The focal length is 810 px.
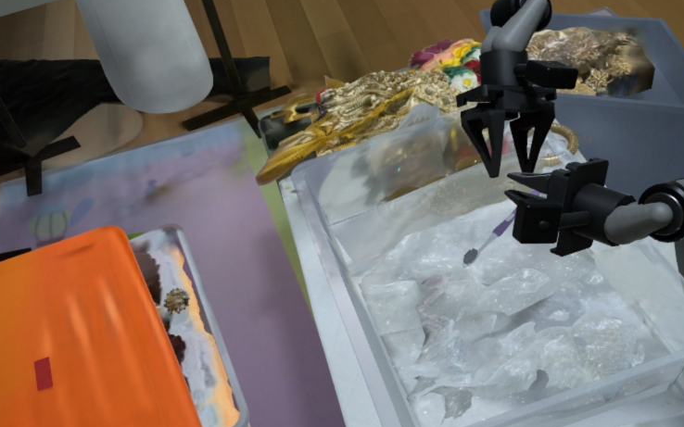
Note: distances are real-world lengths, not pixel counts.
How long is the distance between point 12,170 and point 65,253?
96.8 centimetres

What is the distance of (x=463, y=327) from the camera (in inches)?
41.34

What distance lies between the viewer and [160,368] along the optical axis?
1186mm

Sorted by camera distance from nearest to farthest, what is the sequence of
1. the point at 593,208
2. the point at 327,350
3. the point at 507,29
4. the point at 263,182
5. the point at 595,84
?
the point at 593,208 < the point at 507,29 < the point at 327,350 < the point at 263,182 < the point at 595,84

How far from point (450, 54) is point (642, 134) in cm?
44.3

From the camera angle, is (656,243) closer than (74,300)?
Yes

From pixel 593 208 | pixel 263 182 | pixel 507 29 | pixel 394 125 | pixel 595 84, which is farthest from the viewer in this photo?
pixel 595 84

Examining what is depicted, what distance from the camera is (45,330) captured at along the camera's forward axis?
4.214 feet

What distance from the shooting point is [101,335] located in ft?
4.103

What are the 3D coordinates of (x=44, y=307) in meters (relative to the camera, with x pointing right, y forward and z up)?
(-0.486, 1.320, -0.154)

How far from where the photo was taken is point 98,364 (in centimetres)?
121.3

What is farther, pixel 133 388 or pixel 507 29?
pixel 133 388

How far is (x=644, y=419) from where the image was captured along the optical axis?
94.6cm

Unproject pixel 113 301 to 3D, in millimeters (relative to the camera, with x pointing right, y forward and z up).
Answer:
(-365, 1295, -141)

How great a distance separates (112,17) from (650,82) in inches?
42.61

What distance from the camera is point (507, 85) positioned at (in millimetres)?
920

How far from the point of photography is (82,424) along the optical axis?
114.2 cm

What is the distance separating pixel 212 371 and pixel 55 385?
0.760ft

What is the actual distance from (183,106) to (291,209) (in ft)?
1.903

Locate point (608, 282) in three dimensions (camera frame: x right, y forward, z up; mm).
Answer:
(348, 1059, -90)

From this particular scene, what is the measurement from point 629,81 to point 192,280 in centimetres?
93.6

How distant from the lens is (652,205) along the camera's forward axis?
0.778 metres
